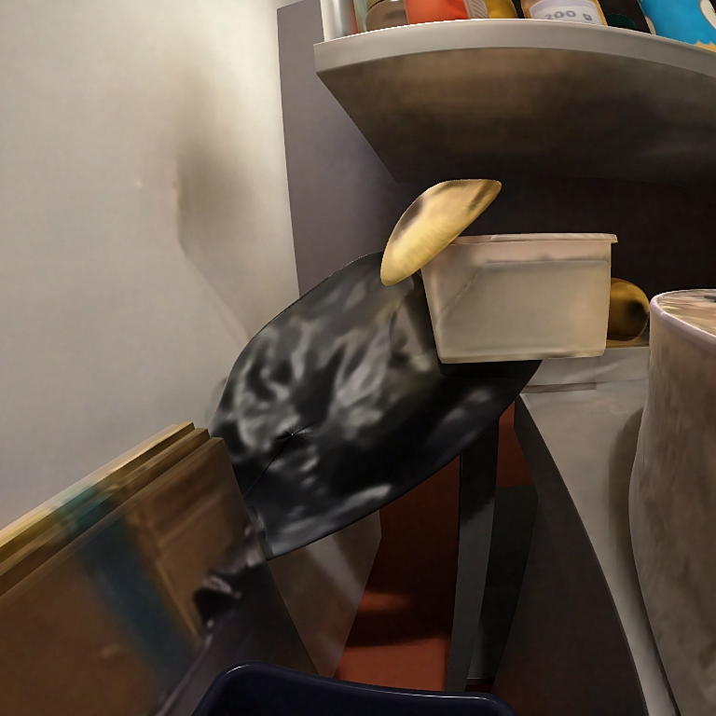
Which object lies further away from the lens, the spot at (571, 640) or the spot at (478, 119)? the spot at (478, 119)
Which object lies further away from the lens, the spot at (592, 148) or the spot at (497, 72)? the spot at (592, 148)
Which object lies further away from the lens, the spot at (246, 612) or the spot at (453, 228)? the spot at (246, 612)
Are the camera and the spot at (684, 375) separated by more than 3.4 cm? yes
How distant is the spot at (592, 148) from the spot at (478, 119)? 17.5 cm
